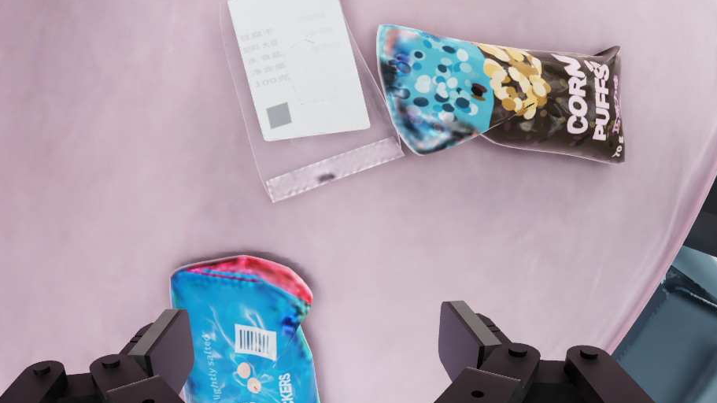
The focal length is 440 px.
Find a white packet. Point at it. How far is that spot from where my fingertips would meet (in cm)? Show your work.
Where the fingertips would meet: at (314, 326), depth ≈ 14.9 cm
White packet: at (288, 105), depth ≈ 26.8 cm
Ahead = object depth − fingertip depth = 26.8 − 14.9 = 11.9 cm
Right of the fingertips ≈ -2.0 cm
Down from the fingertips ≈ -11.5 cm
Straight-line distance = √(ahead² + right² + down²) = √(11.9² + (-2.0)² + (-11.5)²) = 16.7 cm
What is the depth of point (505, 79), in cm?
25.0
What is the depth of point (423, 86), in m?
0.263
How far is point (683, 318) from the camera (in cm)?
40.8
